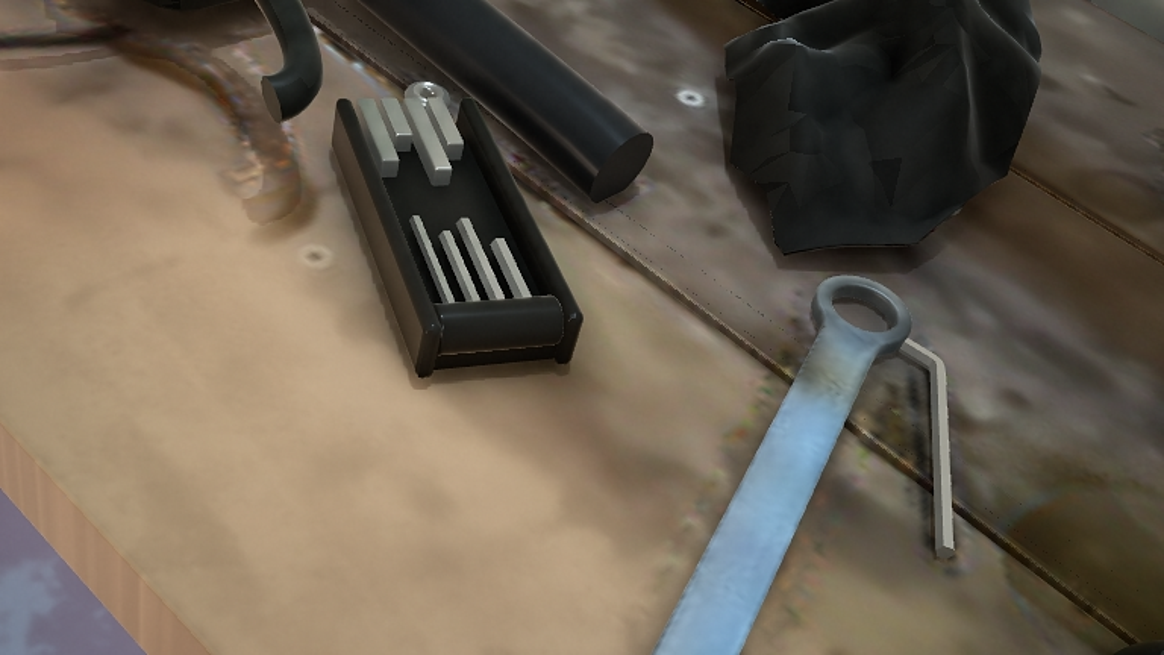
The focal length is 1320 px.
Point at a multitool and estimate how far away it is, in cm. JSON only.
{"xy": [459, 313], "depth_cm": 27.5}
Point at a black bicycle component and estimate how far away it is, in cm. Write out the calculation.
Location: (599, 126)
Endpoints: (482, 105), (538, 41)
Span in pixels = sqrt((538 - 482)^2 + (105 - 41)^2) = 85 px
Real span: about 2.2 cm
Depth = focal length * real span / span in pixels = 1320 * 2.2 / 85 = 34.2 cm
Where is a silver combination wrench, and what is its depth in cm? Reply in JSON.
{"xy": [838, 349], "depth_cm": 30.9}
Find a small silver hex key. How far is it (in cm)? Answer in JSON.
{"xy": [938, 370], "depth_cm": 31.4}
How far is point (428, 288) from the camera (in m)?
0.29
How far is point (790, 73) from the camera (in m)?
0.35
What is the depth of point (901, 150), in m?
0.35
